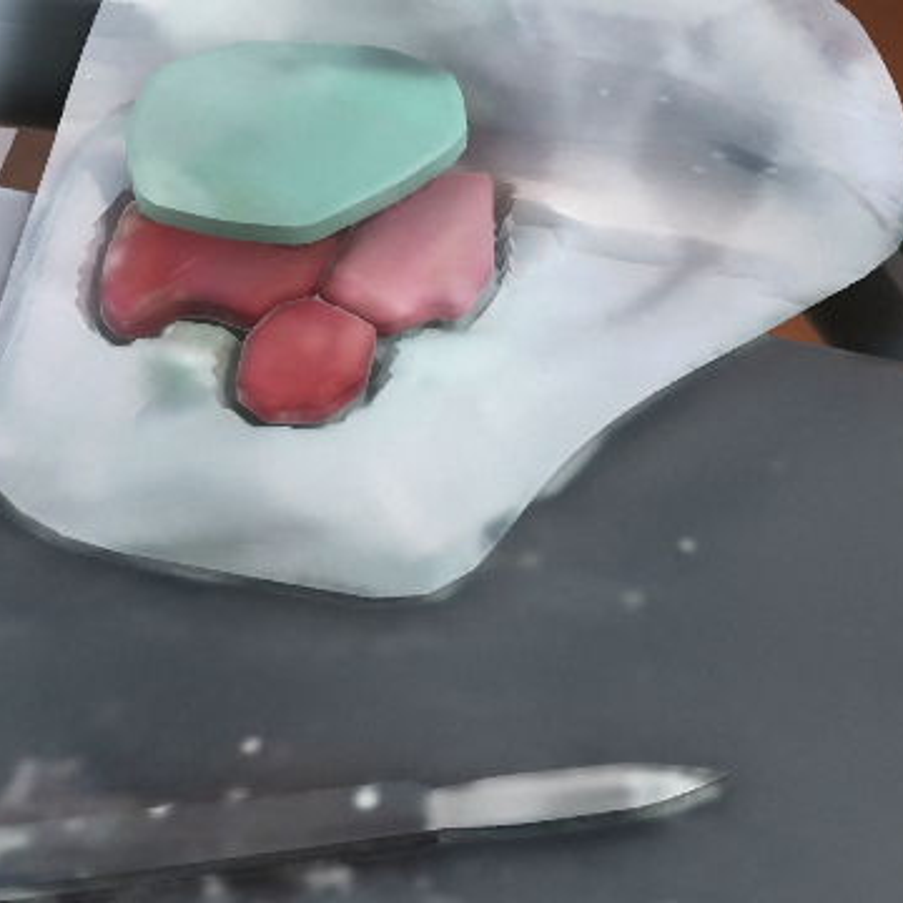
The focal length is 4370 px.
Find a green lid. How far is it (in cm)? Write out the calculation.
Position in the image: (237, 149)
Opposite edges: (125, 135), (461, 150)
Span in the image = √((461 - 125)² + (150 - 135)²) = 336 px
True span ≈ 5.9 cm
Distance from the camera = focal length × true span / span in the image = 4370 × 5.9 / 336 = 76.7 cm
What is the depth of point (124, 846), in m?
0.694
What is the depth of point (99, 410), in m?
0.742
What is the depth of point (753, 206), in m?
0.766
